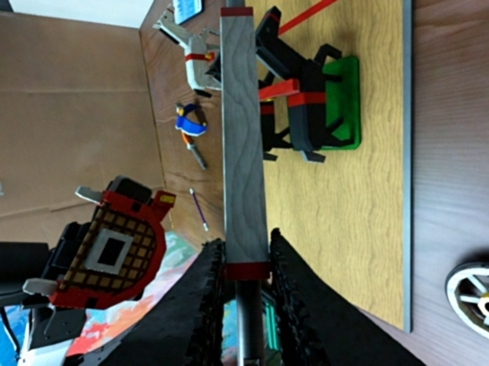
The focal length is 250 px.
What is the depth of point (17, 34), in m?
0.76
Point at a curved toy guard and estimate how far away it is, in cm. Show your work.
Location: (195, 128)
Edges: (182, 108), (196, 135)
Size in the image = √((196 − 182)² + (135 − 108)²) = 30 px
Real size ≈ 7.3 cm
Distance from the camera = focal length × real size / size in the image = 250 × 7.3 / 30 = 60.8 cm
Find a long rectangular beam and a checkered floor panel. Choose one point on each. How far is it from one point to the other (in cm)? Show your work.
Long rectangular beam: at (242, 204), depth ≈ 9.5 cm
Checkered floor panel: at (119, 233), depth ≈ 18.4 cm
Difference in the image plane ≈ 9.7 cm
Depth difference = 18.4 − 9.5 = 8.9 cm
Distance = √(difference in the image plane² + depth difference²) = √(9.7² + 8.9²) = 13.2 cm
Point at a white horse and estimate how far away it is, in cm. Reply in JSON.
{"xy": [200, 62], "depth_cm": 43.8}
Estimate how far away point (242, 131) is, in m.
0.10
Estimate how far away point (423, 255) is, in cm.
26.1
